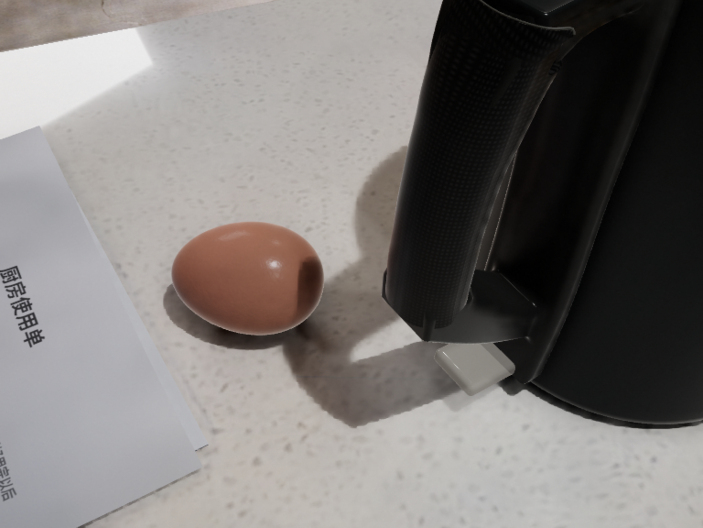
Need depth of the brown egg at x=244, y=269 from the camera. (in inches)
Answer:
11.7
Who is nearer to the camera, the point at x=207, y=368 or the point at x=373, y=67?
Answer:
point at x=207, y=368
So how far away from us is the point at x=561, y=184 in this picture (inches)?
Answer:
9.6
